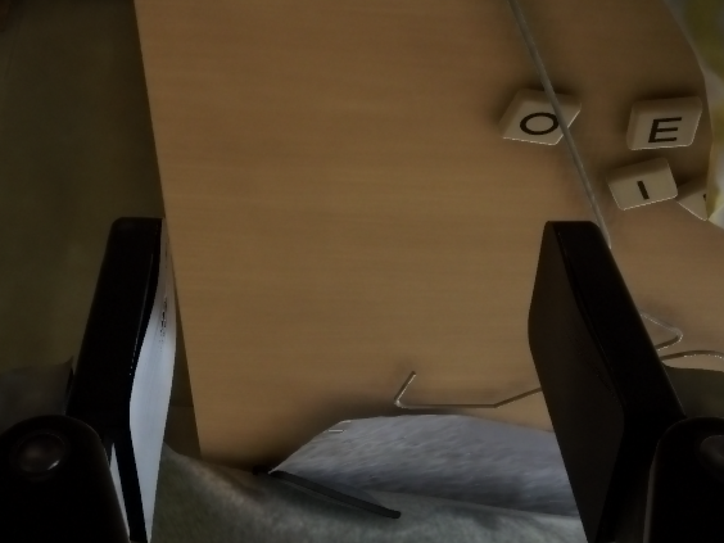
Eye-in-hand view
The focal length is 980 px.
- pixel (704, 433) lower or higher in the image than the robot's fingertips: lower
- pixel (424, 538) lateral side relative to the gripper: right
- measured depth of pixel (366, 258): 35.8 centimeters
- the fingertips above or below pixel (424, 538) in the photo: above
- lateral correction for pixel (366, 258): right
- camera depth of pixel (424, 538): 51.2 centimeters
